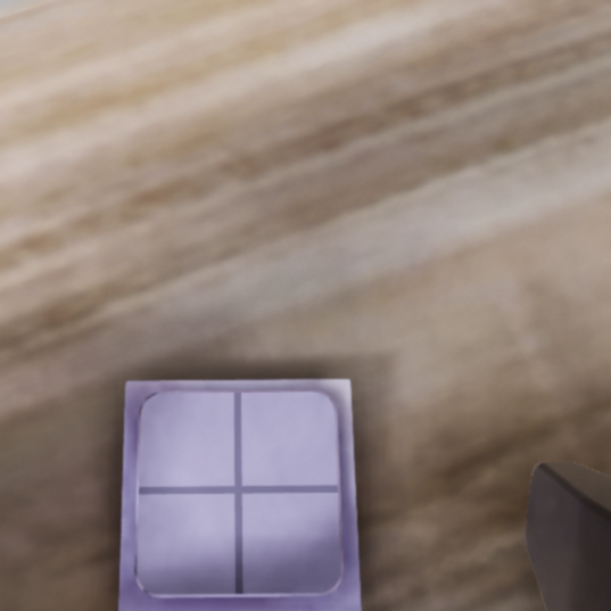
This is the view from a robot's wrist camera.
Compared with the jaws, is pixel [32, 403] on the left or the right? left
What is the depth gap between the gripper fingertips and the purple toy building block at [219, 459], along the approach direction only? approximately 1.8 cm
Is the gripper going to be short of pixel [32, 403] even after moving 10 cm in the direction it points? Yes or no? no
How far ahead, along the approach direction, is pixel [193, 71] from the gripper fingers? approximately 7.9 cm
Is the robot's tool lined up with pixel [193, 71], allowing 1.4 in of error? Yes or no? no
